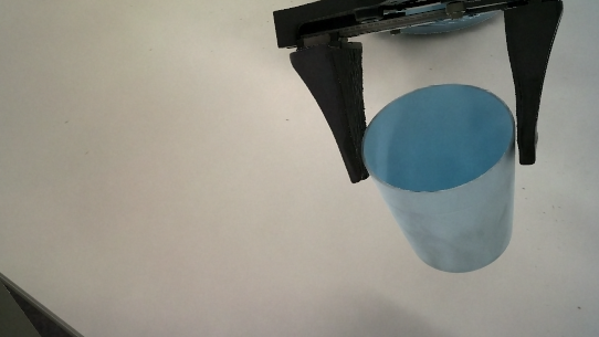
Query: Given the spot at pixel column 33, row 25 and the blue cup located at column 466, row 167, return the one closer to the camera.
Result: the blue cup located at column 466, row 167
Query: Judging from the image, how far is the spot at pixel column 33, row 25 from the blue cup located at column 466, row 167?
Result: around 50.4 cm
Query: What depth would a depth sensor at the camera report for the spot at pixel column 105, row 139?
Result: around 55.9 cm
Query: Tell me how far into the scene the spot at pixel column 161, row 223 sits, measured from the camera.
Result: around 48.8 cm
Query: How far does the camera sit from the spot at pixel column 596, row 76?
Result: around 54.8 cm
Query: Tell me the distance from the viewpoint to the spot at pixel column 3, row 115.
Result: around 59.6 cm
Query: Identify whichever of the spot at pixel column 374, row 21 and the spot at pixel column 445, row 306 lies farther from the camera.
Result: the spot at pixel column 445, row 306
